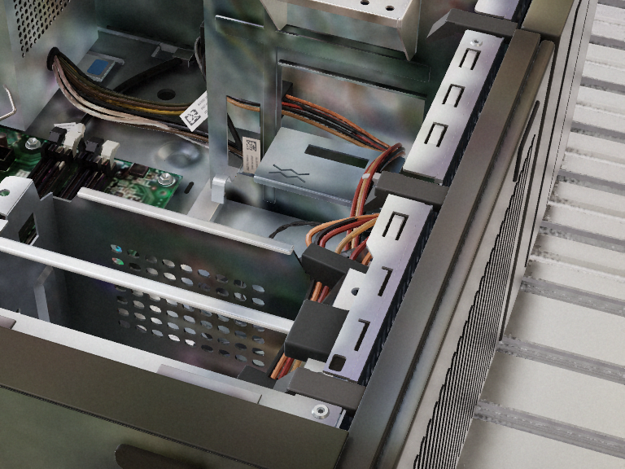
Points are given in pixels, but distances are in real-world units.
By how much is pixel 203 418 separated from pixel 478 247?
10.7 centimetres

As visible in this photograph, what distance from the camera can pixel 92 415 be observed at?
36.0 centimetres

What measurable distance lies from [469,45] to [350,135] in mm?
168

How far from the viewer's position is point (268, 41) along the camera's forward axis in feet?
1.917

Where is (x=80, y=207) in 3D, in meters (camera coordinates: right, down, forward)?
(-0.080, -0.009, 0.465)

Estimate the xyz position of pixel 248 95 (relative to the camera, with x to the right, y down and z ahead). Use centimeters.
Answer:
(-2.9, -6.3, 61.2)

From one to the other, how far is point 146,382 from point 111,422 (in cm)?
1.5

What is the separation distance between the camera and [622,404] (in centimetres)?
58.7

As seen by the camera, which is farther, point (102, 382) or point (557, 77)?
point (557, 77)

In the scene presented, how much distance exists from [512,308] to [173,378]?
28.0 centimetres

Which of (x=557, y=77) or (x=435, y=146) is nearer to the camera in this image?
(x=435, y=146)

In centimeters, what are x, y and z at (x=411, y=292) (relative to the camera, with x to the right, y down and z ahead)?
(2.9, 1.7, 39.7)

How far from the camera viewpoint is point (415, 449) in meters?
0.388

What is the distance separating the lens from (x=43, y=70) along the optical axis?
694mm

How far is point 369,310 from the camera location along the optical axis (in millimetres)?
393

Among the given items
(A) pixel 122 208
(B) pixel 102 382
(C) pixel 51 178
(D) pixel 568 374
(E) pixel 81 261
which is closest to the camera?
(B) pixel 102 382

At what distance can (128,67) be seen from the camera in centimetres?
73.5

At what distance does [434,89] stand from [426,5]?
42 mm

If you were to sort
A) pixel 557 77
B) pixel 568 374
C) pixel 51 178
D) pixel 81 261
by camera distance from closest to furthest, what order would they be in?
pixel 81 261 → pixel 557 77 → pixel 568 374 → pixel 51 178

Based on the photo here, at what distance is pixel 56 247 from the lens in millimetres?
481

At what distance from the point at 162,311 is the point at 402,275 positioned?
11.9cm

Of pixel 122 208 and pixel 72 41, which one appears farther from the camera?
pixel 72 41

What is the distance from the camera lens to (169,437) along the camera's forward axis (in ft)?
1.164
